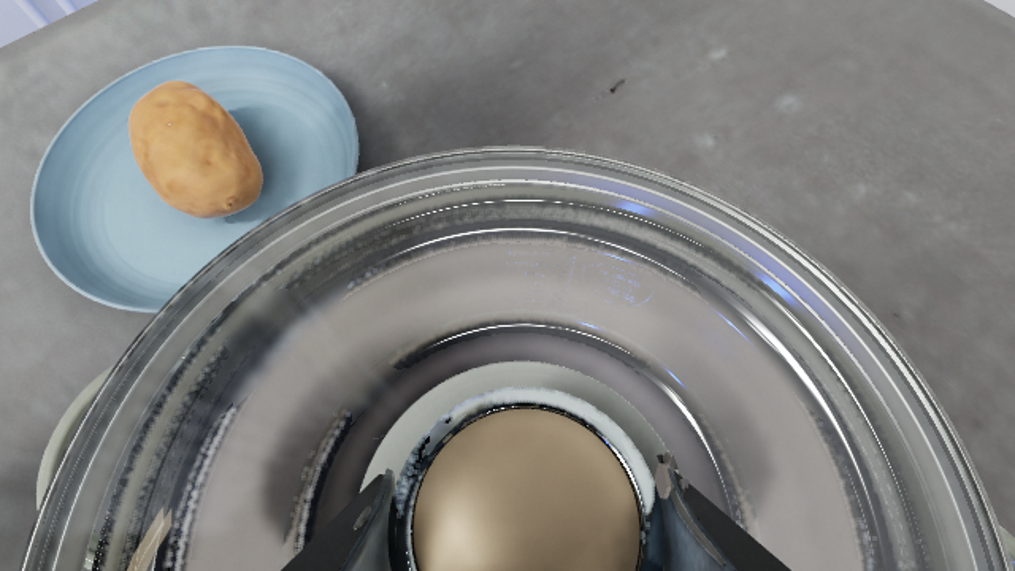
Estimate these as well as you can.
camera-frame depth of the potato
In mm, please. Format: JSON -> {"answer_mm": 299}
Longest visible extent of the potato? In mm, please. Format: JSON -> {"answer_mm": 85}
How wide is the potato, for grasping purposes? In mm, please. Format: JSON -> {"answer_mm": 60}
